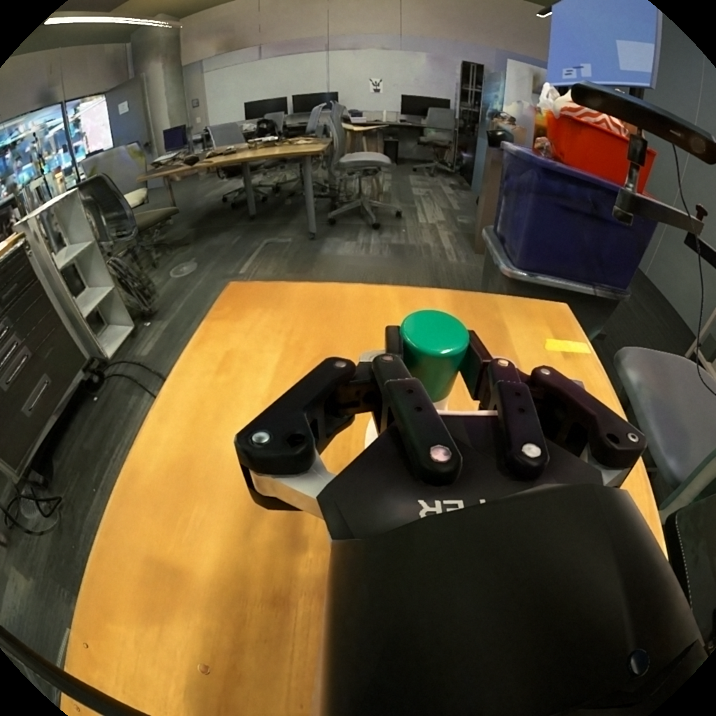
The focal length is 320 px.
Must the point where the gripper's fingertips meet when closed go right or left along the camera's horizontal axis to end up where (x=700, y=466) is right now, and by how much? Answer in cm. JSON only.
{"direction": "right", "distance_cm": 62.6}

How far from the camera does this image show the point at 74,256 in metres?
1.047

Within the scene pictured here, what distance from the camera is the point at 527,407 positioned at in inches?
3.50

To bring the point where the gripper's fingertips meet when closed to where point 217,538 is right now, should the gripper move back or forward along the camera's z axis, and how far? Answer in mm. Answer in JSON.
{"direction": "forward", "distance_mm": 59}

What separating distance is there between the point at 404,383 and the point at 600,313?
1403 millimetres

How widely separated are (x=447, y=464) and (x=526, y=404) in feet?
0.129

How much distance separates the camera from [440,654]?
0.082 feet

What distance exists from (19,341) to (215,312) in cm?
111.7

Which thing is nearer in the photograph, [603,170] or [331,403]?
[331,403]

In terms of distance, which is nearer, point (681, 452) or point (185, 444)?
point (185, 444)

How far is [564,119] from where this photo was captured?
0.623 m

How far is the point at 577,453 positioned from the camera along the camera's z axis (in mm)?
100

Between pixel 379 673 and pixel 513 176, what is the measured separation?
1.264m

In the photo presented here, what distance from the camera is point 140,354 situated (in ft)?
4.758

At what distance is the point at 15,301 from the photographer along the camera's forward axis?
67.9 centimetres

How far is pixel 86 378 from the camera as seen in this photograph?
3.633 feet

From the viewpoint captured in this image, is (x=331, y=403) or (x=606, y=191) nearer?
(x=331, y=403)

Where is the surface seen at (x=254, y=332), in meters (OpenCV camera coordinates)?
(-0.141, -0.035, 0.417)

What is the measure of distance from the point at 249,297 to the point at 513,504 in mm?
493

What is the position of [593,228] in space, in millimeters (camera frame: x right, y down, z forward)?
(819, -449, 829)

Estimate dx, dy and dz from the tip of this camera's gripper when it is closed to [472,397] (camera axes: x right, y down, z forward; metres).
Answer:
(0.015, 0.026, -0.029)

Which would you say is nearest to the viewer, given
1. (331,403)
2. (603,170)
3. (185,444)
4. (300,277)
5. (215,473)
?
(331,403)

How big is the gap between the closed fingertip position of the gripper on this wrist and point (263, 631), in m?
0.247

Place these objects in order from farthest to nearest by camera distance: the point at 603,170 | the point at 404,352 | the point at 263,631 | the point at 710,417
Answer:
the point at 603,170
the point at 710,417
the point at 263,631
the point at 404,352

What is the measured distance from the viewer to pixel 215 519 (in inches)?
9.48

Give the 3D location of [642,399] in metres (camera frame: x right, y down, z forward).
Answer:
(0.695, 0.102, 0.553)

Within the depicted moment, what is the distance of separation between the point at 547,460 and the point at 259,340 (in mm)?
385
